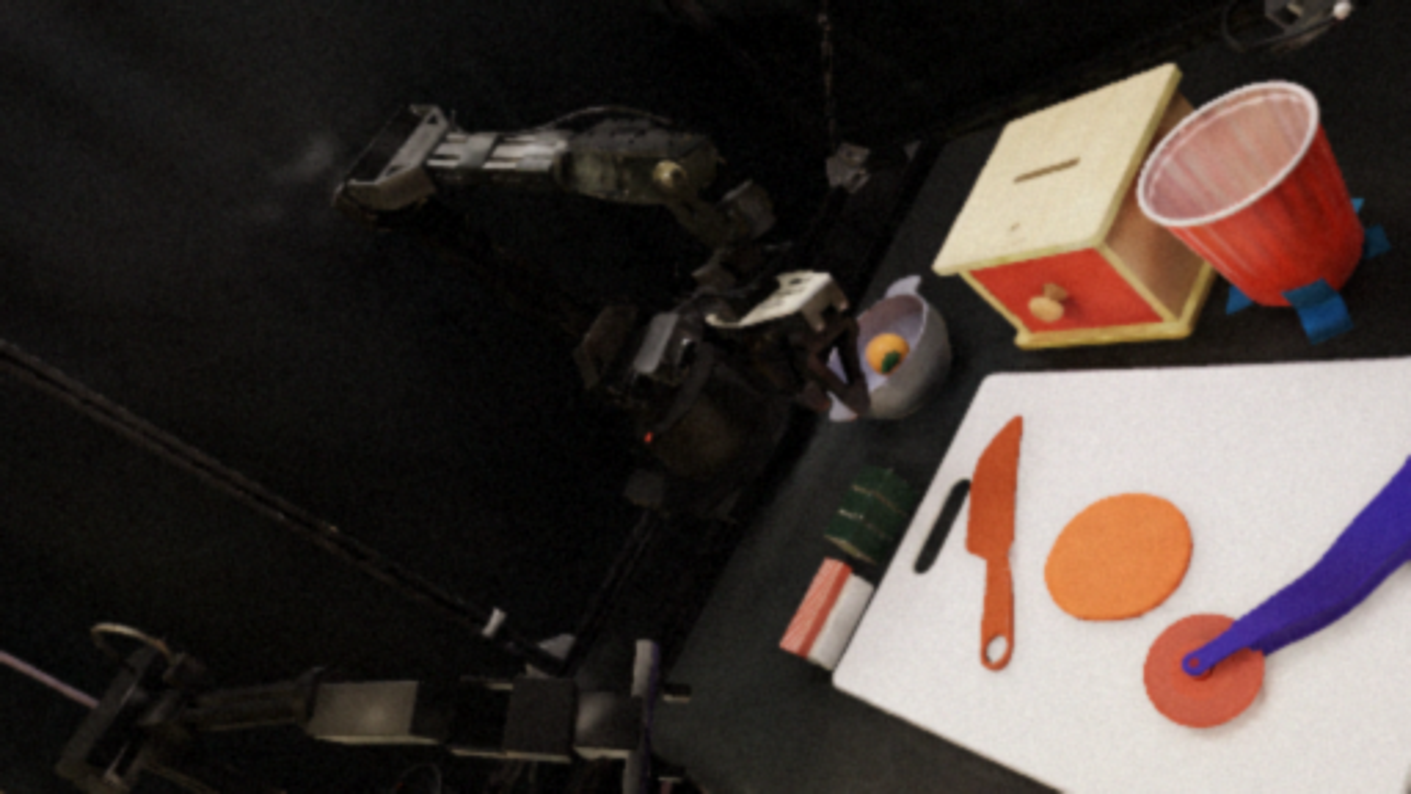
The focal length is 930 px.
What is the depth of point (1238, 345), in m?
0.581
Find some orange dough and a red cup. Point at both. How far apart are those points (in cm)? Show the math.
Orange dough: at (1084, 574), depth ~ 55.2 cm
Red cup: at (1224, 188), depth ~ 58.1 cm
Gap across the image ~ 25.5 cm
Depth gap = 58.1 - 55.2 = 2.9 cm
Distance = sqrt(gap across the image**2 + depth gap**2) = sqrt(25.5**2 + 2.9**2) = 25.7 cm
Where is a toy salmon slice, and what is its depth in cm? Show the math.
Position in the image: (836, 572)
Edges: (792, 653), (840, 563)
Size in pixels = sqrt((840 - 792)**2 + (653 - 563)**2) = 102 px
Actual size ~ 7.7 cm
Depth = focal length * actual size / size in pixels = 930 * 7.7 / 102 = 70.2 cm
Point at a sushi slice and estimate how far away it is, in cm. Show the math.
Position in the image: (886, 489)
Edges: (860, 471), (914, 503)
Size in pixels = sqrt((914 - 860)**2 + (503 - 471)**2) = 63 px
Actual size ~ 4.9 cm
Depth = focal length * actual size / size in pixels = 930 * 4.9 / 63 = 72.3 cm
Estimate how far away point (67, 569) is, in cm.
85.6
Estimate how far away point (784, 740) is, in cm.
69.3
